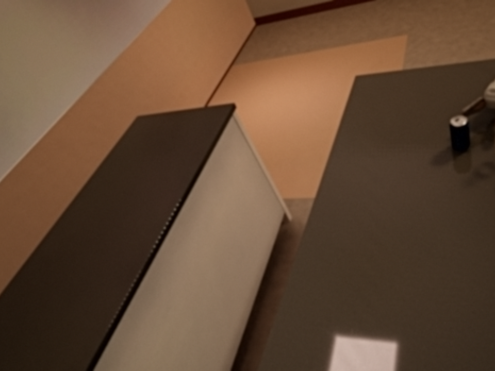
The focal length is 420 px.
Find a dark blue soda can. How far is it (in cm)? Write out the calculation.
Location: (462, 135)
Edges: (458, 115), (461, 150)
Span in the image = √((461 − 458)² + (150 − 115)²) = 35 px
Physical span ≈ 12.8 cm
Distance from the camera = focal length × physical span ÷ span in the image = 420 × 12.8 ÷ 35 = 153.6 cm
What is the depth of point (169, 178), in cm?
188.4
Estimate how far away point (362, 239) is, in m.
1.423
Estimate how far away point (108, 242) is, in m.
1.709
